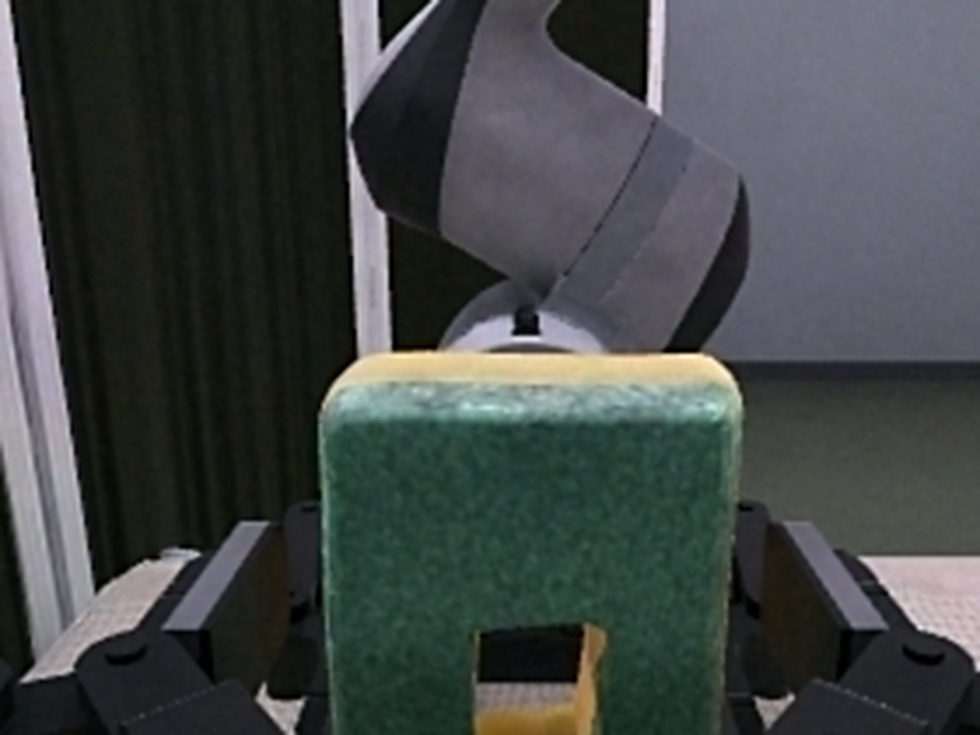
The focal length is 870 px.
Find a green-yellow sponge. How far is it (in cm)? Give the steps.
Position in the image: (404, 453)
Edge pixels: (322, 562), (730, 566)
Apparent span = √((730 − 322)² + (566 − 562)²) = 408 px
True span ≈ 6.5 cm
Depth = focal length × true span / apparent span = 870 × 6.5 / 408 = 13.9 cm
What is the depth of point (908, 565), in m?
0.629
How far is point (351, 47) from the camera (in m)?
1.163
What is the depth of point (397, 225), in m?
1.253
